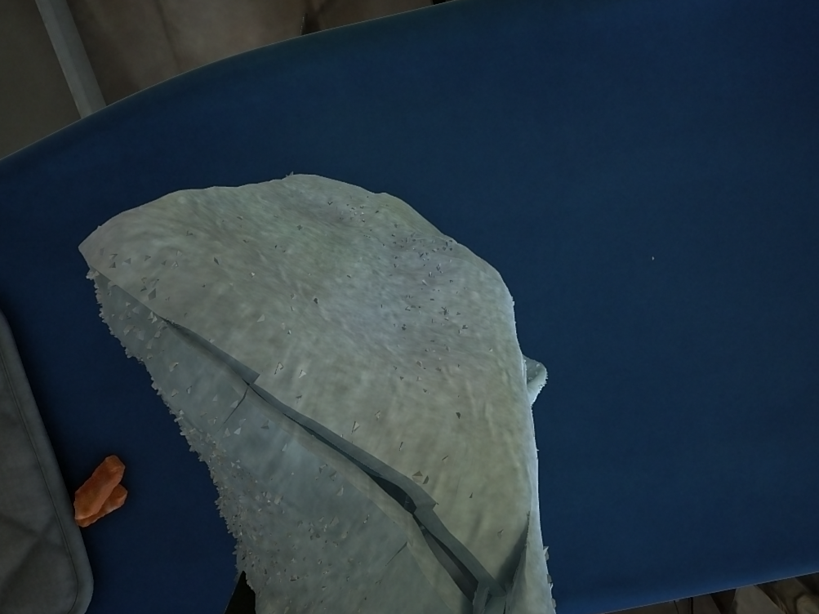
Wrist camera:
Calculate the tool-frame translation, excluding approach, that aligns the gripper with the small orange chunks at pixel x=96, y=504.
It's 15.2 centimeters to the left and 5.9 centimeters down in the gripper's frame.

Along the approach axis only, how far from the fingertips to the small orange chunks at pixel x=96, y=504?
Around 12.7 centimeters forward.

